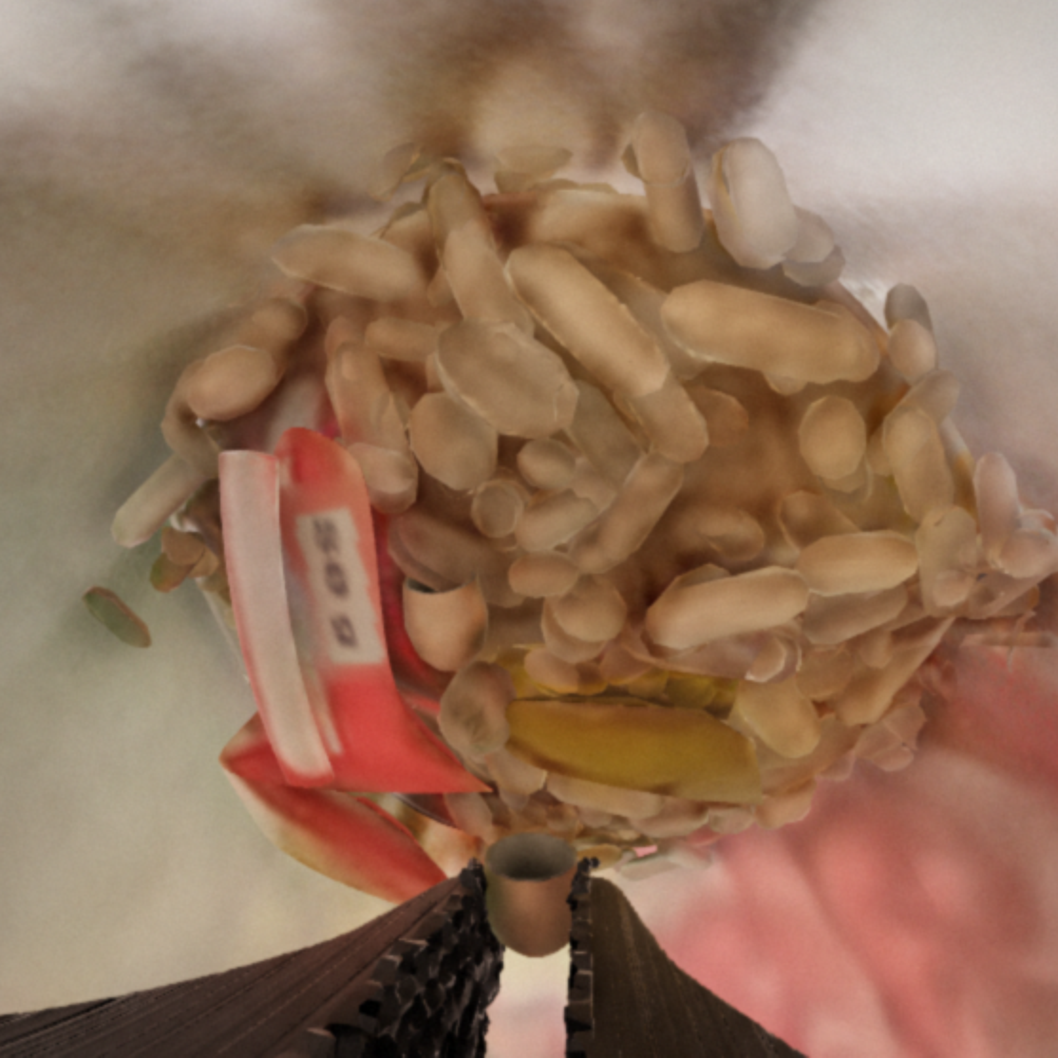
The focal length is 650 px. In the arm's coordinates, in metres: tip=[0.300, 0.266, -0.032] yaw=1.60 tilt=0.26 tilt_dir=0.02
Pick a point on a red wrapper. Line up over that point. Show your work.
Red wrapper: pixel (314, 549)
Where the gripper would land: (556, 746)
Error right in the image ≈ -0.041 m
Error up in the image ≈ 0.036 m
Image right, in the arm's axes = (cos(yaw), sin(yaw)) = (cos(1.60), sin(1.60)) = (-0.029, 1.000)
Image up, in the arm's axes = (-sin(yaw), cos(yaw)) = (-1.000, -0.029)
Move = error right * image right + error up * image up = -0.041 * (-0.029, 1.000) + 0.036 * (-1.000, -0.029) = (-0.035, -0.042) m
New position = tip + move = (0.300, 0.266) + (-0.035, -0.042) = (0.265, 0.224) m
Distance to move = sqrt((-0.035)^2 + (-0.042)^2) = 0.055 m
Lined up to begin with (within 0.02 m)? 0.055 >= 0.02, so no
